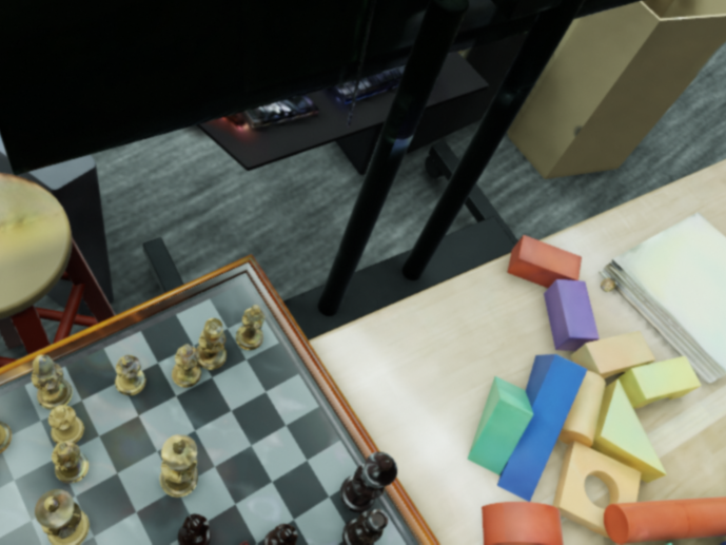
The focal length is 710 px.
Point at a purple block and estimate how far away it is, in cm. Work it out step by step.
Pixel: (564, 306)
Edge pixels: (549, 319), (592, 308)
Span in the image = √((592 - 549)² + (319 - 308)²) = 44 px
Actual span ≈ 5.0 cm
Depth = focal length · actual span / span in the image = 710 · 5.0 / 44 = 80.7 cm
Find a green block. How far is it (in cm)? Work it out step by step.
Pixel: (488, 451)
Edge pixels: (489, 469), (517, 385)
Span in the image = √((517 - 489)² + (469 - 385)²) = 89 px
Actual span ≈ 9.9 cm
Depth = focal length · actual span / span in the image = 710 · 9.9 / 89 = 79.0 cm
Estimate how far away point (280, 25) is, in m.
0.987
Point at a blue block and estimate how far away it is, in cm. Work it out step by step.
Pixel: (543, 431)
Edge pixels: (506, 490), (563, 358)
Span in the image = √((563 - 506)² + (490 - 358)²) = 144 px
Actual span ≈ 14.8 cm
Depth = focal length · actual span / span in the image = 710 · 14.8 / 144 = 73.0 cm
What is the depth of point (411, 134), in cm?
118.9
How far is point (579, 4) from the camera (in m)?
1.110
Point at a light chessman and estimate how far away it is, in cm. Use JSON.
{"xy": [70, 466], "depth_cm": 60.5}
